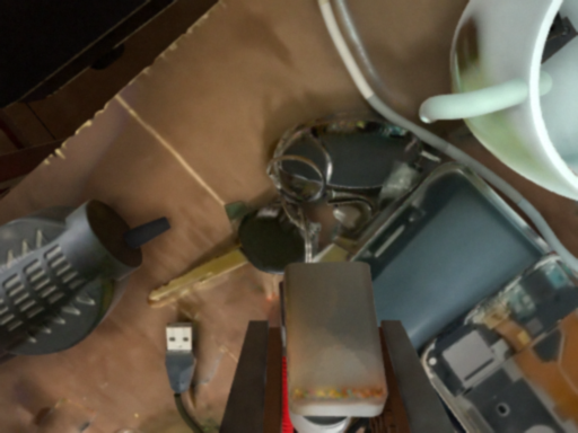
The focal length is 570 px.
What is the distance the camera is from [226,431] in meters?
0.096

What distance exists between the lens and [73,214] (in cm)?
23.2

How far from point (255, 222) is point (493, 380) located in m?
0.122

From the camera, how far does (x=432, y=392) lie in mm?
105

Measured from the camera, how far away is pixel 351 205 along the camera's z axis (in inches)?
9.96

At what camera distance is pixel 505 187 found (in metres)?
0.251

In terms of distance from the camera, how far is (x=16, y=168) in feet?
2.387

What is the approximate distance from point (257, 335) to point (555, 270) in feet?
0.542

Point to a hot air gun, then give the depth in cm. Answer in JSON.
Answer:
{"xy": [67, 257], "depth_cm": 22.7}

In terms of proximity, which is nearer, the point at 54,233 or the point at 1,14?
the point at 54,233

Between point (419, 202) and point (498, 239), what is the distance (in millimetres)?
38

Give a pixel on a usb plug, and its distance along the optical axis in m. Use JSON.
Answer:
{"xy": [183, 376], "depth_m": 0.272}

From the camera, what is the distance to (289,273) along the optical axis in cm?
10.9

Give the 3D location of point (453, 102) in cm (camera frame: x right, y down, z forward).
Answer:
(4.7, -3.3, 16.2)

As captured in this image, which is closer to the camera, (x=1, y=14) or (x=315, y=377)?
(x=315, y=377)

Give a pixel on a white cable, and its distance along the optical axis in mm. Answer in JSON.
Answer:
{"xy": [331, 28], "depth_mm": 231}

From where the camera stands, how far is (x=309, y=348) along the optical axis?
3.94 inches

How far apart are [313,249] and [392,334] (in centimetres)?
12.3

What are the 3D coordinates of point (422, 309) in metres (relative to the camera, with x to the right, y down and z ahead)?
(0.057, 0.040, 0.244)

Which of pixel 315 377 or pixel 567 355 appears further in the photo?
pixel 567 355
